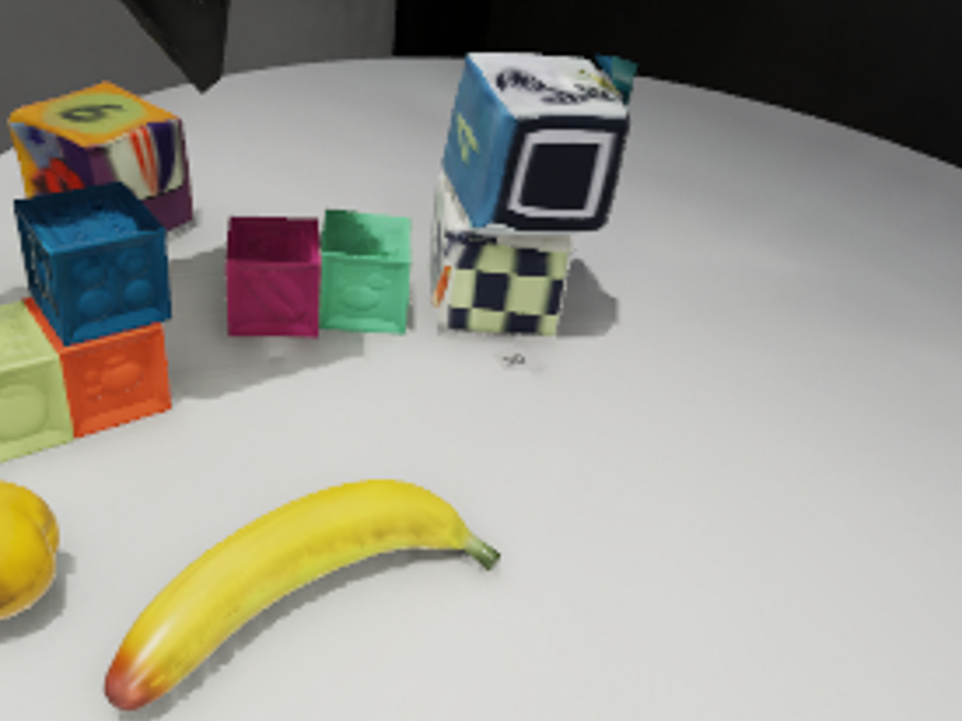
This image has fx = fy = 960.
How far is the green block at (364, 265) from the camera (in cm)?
61.5
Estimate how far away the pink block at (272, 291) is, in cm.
58.9
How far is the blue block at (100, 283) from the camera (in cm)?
47.7
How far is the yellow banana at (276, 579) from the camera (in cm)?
42.2
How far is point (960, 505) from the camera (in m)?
0.537
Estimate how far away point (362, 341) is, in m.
0.593
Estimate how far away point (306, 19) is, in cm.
149.4
